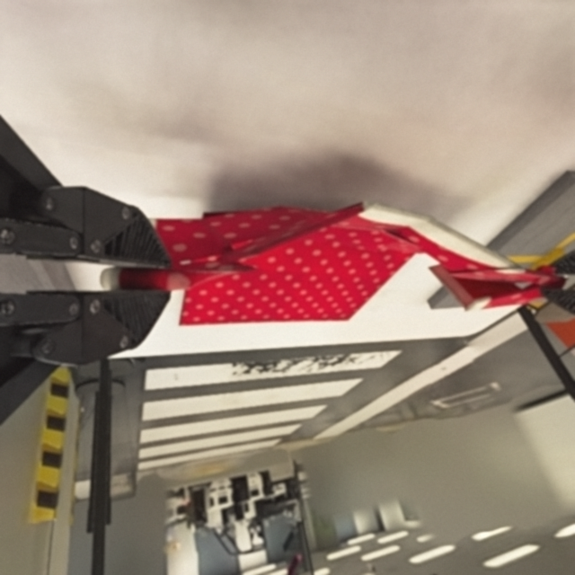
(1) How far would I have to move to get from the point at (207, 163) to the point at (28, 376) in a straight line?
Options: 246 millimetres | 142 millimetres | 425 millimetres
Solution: 246 millimetres
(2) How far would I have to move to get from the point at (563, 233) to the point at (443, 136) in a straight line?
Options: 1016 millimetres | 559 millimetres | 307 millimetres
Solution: 307 millimetres
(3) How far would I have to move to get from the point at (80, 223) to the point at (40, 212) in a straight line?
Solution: 15 millimetres
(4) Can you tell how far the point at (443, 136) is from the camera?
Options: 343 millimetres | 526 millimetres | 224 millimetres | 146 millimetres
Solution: 343 millimetres
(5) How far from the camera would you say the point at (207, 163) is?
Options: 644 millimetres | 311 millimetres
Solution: 311 millimetres
